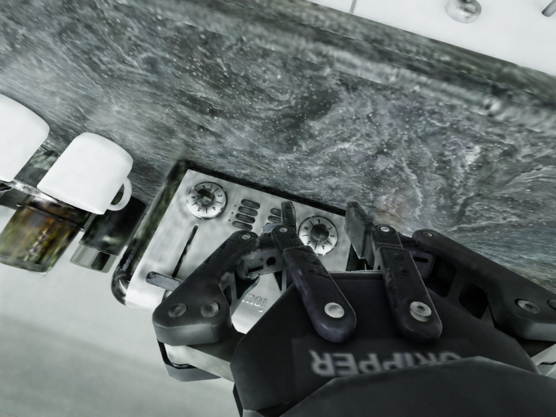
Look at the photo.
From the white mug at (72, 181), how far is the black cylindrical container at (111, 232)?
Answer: ~0.273 metres
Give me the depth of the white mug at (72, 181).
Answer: ~0.301 metres
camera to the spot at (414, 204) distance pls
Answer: ~0.260 metres
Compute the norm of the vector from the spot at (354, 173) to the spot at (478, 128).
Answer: ~0.101 metres
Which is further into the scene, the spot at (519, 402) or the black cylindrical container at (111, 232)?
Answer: The black cylindrical container at (111, 232)
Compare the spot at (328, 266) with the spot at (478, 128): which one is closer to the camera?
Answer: The spot at (478, 128)
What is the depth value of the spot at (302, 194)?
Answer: ~0.313 metres
